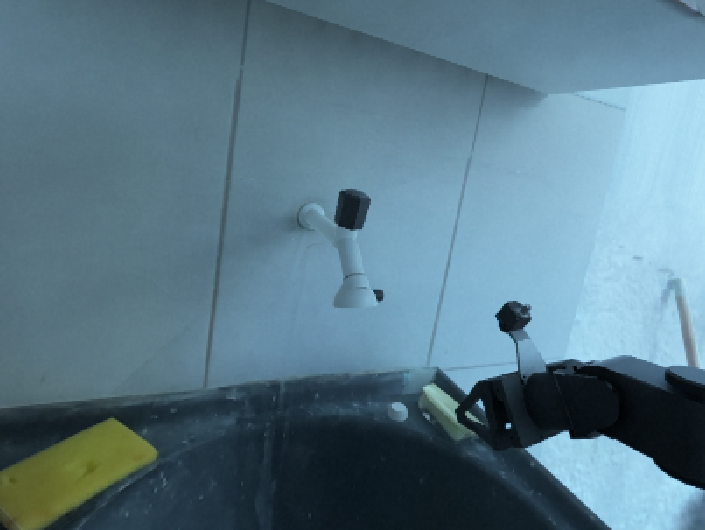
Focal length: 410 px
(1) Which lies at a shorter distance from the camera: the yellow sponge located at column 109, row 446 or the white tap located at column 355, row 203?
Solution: the white tap
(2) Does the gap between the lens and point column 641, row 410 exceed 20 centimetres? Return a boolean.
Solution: true
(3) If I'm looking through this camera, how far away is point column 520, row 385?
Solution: 42 centimetres
